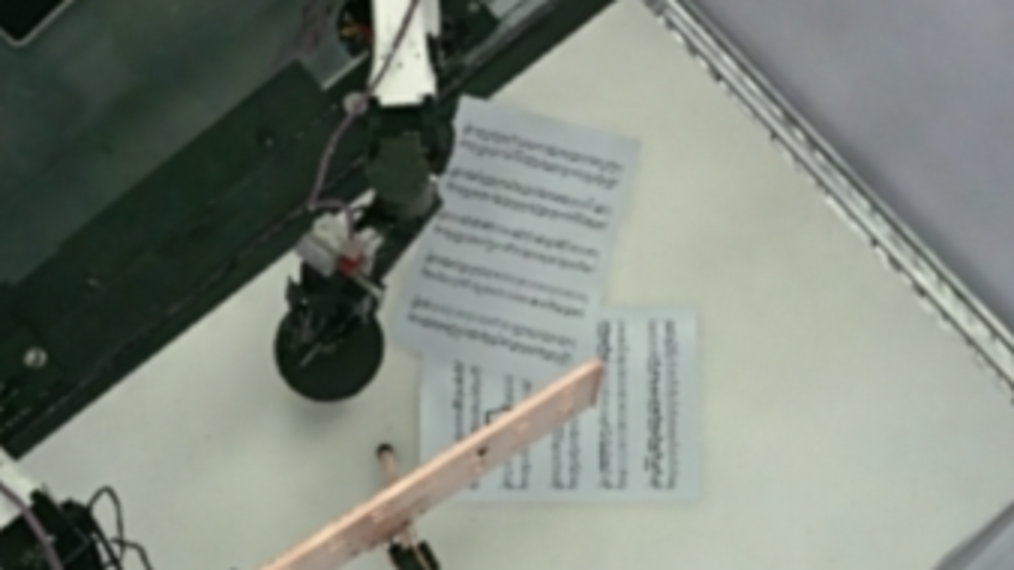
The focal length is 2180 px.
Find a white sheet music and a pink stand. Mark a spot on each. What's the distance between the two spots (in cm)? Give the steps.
White sheet music: pixel (532, 307), depth ≈ 237.7 cm
Pink stand: pixel (430, 493), depth ≈ 176.8 cm
Difference across the image ≈ 10.7 cm
Depth difference = 237.7 − 176.8 = 60.9 cm
Total distance = √(difference across the image² + depth difference²) = √(10.7² + 60.9²) = 61.8 cm
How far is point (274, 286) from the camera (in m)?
2.378
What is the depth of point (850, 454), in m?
2.341
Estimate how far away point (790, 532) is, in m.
2.311
